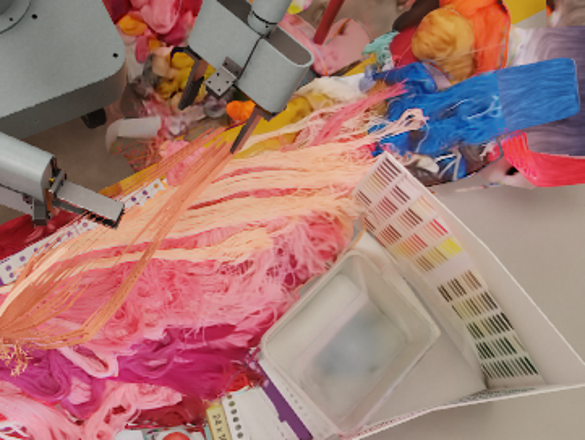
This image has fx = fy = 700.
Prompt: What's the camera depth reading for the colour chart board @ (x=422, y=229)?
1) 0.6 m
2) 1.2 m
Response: 2)

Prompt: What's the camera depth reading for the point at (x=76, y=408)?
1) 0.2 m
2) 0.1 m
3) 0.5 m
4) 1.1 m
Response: 4)

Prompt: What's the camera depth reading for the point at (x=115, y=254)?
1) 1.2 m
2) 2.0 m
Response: 1)

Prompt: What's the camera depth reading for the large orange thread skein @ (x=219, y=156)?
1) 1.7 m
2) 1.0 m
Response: 2)

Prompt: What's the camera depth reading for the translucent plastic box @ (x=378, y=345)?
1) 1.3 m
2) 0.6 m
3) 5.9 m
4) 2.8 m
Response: 1)

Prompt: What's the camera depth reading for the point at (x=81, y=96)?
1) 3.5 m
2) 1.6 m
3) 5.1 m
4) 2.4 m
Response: 2)

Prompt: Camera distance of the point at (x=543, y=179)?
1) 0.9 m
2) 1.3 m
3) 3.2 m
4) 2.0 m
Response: 2)

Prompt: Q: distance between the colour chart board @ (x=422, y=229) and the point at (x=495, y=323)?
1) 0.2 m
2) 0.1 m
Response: 1)

